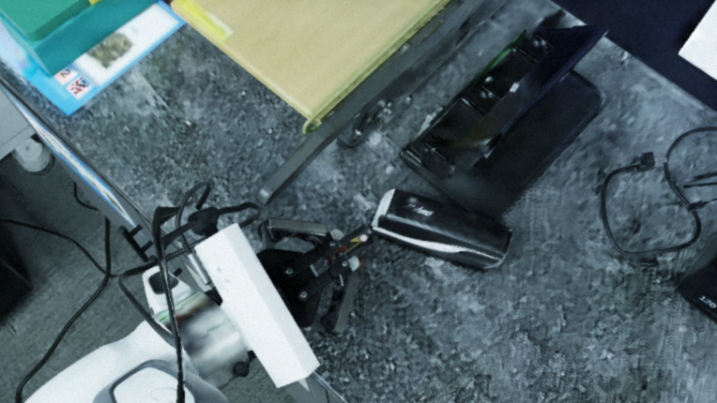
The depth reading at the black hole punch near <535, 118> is 95.4 cm.
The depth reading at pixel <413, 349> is 84.2 cm.
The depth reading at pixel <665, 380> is 82.9 cm.
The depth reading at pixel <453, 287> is 87.3 cm.
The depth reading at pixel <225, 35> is 96.1 cm.
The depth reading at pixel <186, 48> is 101.3 cm.
